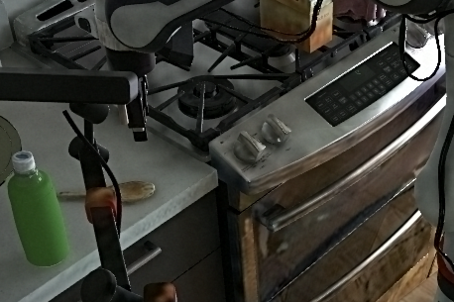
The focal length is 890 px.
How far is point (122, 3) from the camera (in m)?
1.21
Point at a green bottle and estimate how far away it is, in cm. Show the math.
Position in the image: (43, 203)
Edges: (15, 223), (61, 211)
Apparent span = √((61 - 15)² + (223 - 211)²) = 48 px
Physical span ≈ 7.0 cm
Distance from the camera = focal length × physical span / apparent span = 890 × 7.0 / 48 = 129.8 cm
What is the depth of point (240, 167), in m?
1.62
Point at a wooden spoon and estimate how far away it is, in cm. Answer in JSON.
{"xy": [133, 188], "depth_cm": 156.4}
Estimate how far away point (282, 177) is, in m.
1.66
